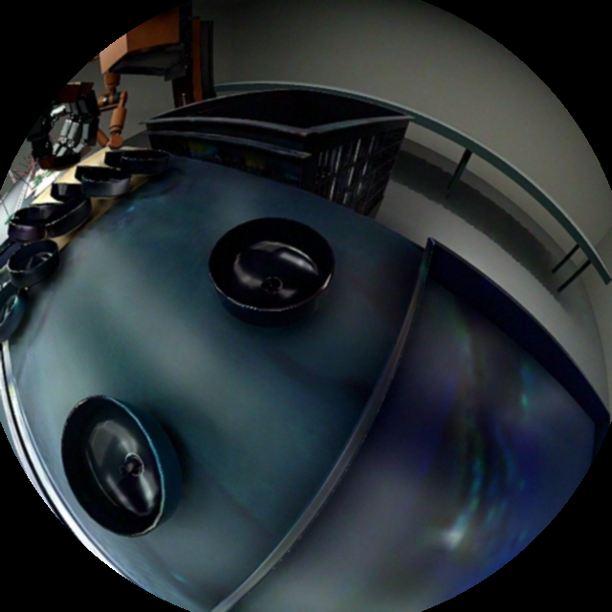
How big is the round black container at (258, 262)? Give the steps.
Physical span ≈ 7.2 cm
Opposite edges: (208, 272), (333, 272)
Span in pixels = 333 - 208 = 125 px
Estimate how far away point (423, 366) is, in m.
0.130
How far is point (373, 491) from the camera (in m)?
0.089
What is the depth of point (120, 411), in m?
0.088
